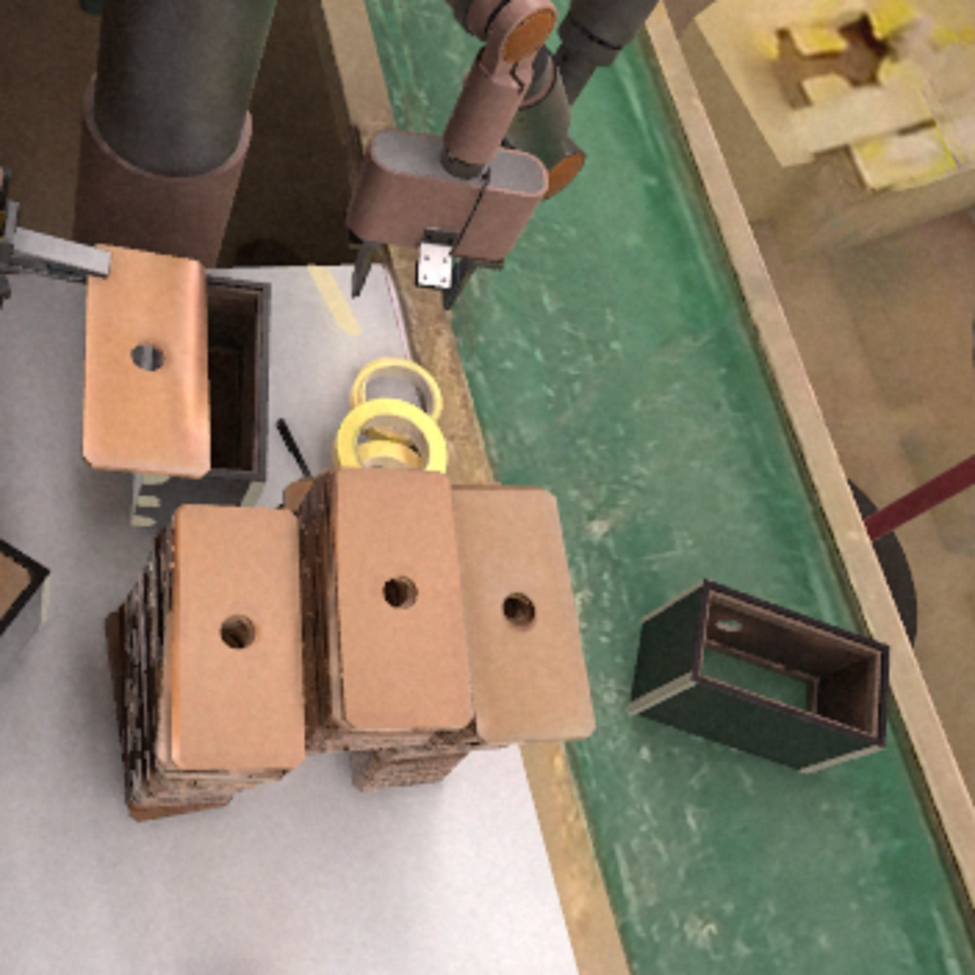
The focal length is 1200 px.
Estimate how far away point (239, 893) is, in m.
1.061
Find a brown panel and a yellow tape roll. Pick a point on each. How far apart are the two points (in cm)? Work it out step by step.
Brown panel: at (150, 425), depth ≈ 88.2 cm
Yellow tape roll: at (403, 367), depth ≈ 130.1 cm
Difference in the image plane ≈ 20.2 cm
Depth difference = 130.1 − 88.2 = 41.9 cm
Distance = √(difference in the image plane² + depth difference²) = √(20.2² + 41.9²) = 46.5 cm
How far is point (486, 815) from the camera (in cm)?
115.3
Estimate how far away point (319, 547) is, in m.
0.898
